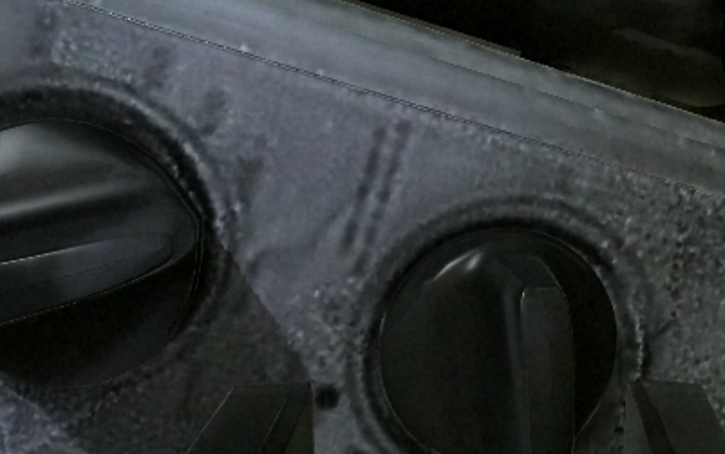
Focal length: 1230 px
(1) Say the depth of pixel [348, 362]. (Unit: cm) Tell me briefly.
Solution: Close to 16.7 centimeters.
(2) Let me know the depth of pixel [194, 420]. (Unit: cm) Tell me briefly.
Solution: I'd say 16.6 centimeters.
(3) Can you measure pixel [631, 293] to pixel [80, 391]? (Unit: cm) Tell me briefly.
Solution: It comes to 7.6 centimeters.
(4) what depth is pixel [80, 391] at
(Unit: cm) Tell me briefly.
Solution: About 16.4 centimeters.
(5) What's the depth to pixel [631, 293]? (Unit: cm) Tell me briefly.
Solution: Close to 17.2 centimeters.
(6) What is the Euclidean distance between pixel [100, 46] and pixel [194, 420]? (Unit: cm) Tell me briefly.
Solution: ~5.0 centimeters
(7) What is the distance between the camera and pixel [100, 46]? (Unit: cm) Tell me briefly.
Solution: I'd say 15.7 centimeters.
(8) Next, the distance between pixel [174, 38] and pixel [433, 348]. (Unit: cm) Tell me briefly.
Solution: Roughly 5.2 centimeters in a straight line.
